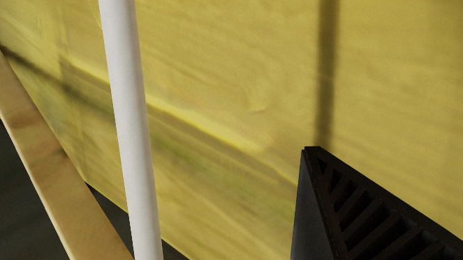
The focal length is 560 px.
[request] What distance separates the wooden clothes rack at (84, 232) from the camera, in centimetres?
[reply] 32.0 cm
[request] How far does the TCP still need to travel forward to reach the level of point (248, 129), in centimetres?
[reply] 19.4 cm
[request] Determine the axial distance between the fingertips and point (381, 69). Give it in centimetres.
[reply] 13.7 cm
[request] Please tell me if, in the camera image, the end effector must shift up or down to be aimed at the wooden clothes rack.
[reply] Down
[request] Is the wooden clothes rack left or right of the robot hand?
[reply] Left
[request] how far is point (381, 69) off the gripper centerline, left or right, in centimetres?
[reply] Right: 9.5 cm
[request] Can you confirm point (248, 129) lies to the right of the end effector? (Y/N)
[reply] Y
